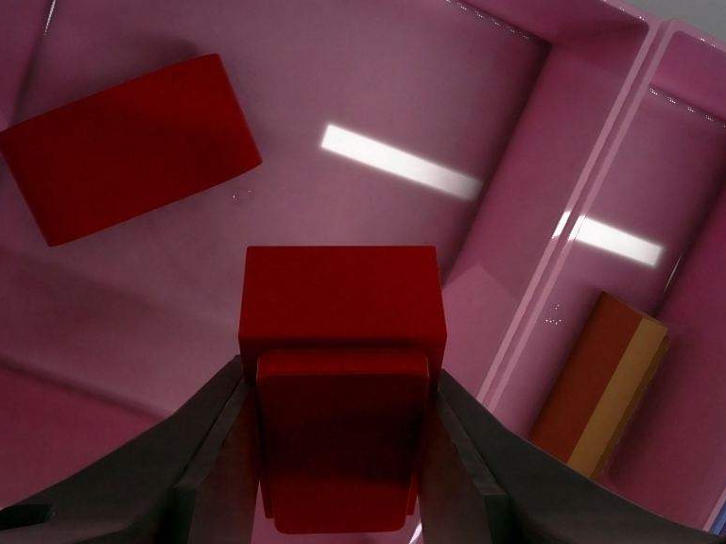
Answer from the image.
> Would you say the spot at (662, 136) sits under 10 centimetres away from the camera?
no
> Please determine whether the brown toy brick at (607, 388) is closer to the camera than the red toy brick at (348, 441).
no
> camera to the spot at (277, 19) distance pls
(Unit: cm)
22.9 centimetres
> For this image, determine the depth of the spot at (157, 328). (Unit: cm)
24.8 centimetres
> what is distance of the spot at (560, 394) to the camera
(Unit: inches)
10.2 inches
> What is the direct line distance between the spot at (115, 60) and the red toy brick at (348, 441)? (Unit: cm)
15.3 centimetres
